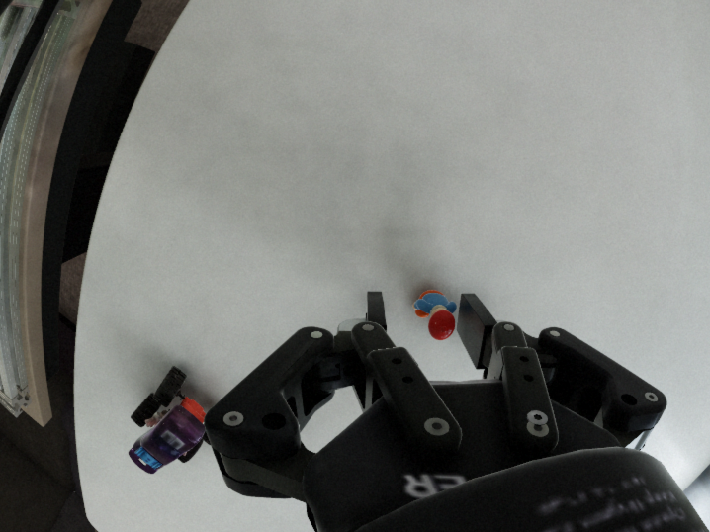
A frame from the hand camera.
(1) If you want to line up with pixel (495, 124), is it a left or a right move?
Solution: right
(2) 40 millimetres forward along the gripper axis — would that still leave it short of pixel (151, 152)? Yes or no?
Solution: No.
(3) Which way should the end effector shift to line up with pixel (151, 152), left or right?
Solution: left
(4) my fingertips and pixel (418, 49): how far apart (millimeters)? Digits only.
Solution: 130
